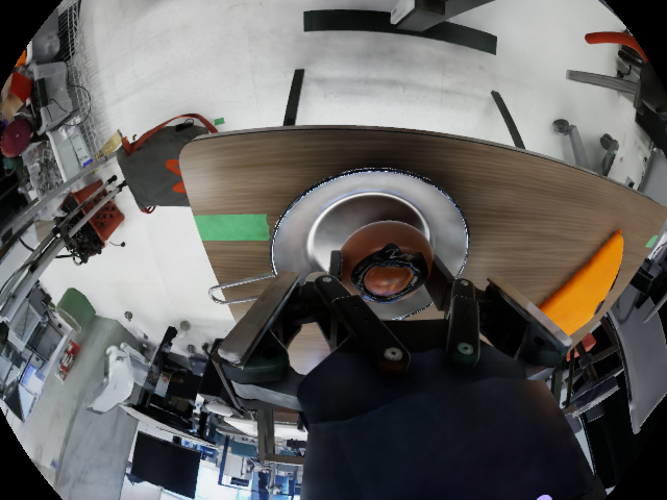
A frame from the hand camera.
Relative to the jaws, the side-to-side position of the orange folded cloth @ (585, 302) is 30.8 centimetres to the right.
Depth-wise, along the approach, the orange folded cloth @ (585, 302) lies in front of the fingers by 2.8 centimetres.
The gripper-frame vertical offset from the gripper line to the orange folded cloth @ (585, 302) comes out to 7.7 centimetres down.
